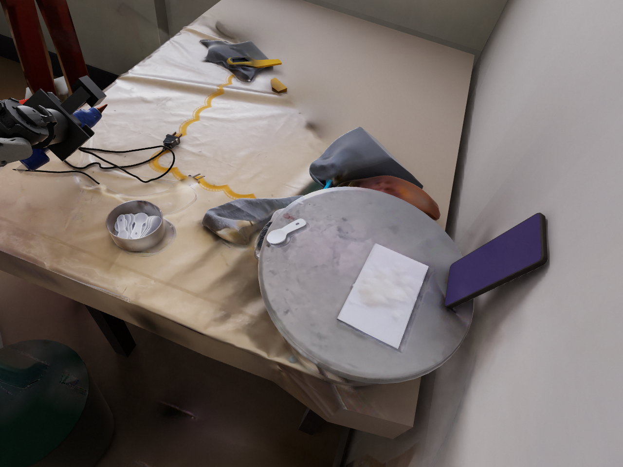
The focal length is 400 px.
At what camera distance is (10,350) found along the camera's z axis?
97.5 cm

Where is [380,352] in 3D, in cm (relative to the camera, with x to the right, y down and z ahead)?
(9.4, 16.0, 53.3)

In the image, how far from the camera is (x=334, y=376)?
636mm

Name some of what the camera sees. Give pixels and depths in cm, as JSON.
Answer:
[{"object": "dark grey rag", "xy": [216, 54], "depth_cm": 115.1}, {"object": "metal tin", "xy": [113, 215], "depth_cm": 74.9}, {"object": "white card", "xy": [382, 278], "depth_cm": 60.2}, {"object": "phone", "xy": [515, 252], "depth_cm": 50.7}, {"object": "grey cake turntable", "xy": [305, 272], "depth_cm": 59.1}]

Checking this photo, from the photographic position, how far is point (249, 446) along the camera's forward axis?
1272 millimetres

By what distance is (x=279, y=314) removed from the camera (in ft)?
1.783

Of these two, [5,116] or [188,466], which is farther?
[188,466]

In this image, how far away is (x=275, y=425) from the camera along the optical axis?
1320 mm

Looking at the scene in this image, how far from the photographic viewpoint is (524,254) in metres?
0.488

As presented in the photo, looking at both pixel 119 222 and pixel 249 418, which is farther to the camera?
pixel 249 418

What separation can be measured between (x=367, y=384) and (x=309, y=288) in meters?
0.203

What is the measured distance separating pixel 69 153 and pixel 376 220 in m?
0.549

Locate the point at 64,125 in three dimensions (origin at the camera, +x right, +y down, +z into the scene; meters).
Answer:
(-0.413, -0.181, 0.662)

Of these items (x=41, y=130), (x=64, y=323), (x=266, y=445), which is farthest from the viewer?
(x=64, y=323)

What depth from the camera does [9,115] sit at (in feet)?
1.737

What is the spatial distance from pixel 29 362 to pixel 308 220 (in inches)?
32.39

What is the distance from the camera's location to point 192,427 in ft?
4.200

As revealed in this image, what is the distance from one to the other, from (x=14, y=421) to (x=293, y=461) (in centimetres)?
78.1
